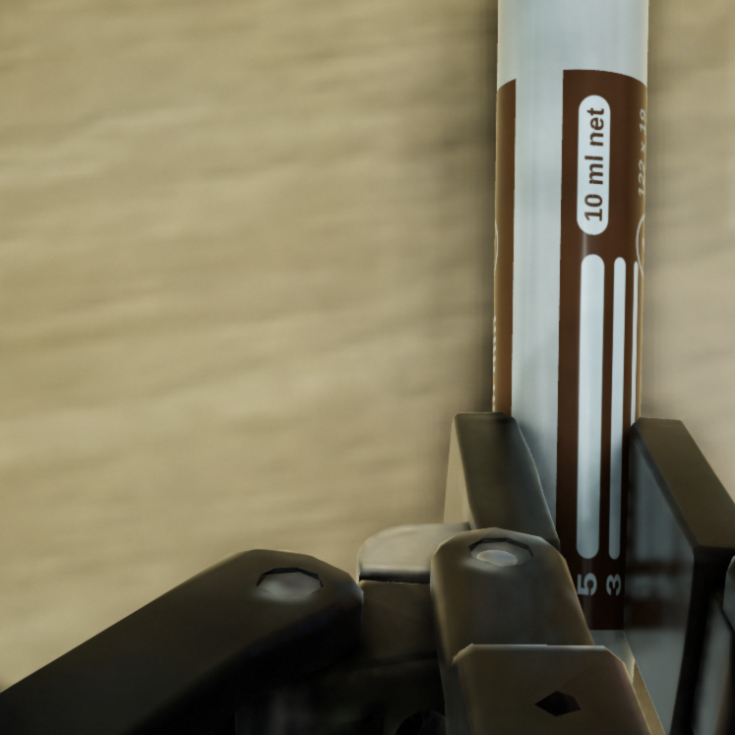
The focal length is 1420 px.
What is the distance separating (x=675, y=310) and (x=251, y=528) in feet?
0.203

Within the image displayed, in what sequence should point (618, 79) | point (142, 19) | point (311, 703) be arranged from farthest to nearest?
point (142, 19) → point (618, 79) → point (311, 703)

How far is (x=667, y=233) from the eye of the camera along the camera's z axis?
0.613 feet

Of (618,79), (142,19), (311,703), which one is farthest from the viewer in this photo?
(142,19)

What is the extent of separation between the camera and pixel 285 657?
0.112 m

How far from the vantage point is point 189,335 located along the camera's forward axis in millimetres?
184

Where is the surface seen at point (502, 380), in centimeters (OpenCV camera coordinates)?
(1.6, 0.2, 16.7)

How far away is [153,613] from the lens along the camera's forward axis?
11.3 cm

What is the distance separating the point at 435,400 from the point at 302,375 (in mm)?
18

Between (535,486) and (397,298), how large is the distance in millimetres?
46

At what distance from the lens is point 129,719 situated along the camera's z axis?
0.099 meters

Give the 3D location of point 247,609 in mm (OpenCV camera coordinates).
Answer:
(-10, 20, 115)

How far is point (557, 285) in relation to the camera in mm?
163

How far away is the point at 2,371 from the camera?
0.598ft

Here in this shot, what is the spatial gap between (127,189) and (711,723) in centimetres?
10.0

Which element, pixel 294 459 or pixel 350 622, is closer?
pixel 350 622

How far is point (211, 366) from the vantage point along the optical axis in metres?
0.183

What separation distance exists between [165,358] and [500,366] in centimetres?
4.5

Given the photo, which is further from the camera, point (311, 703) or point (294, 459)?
point (294, 459)

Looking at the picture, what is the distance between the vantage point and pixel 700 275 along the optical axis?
0.186 metres

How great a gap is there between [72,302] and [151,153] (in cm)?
2.2

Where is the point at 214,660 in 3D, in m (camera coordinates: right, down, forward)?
(-0.012, 0.022, 0.107)

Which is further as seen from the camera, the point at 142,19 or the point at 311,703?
the point at 142,19
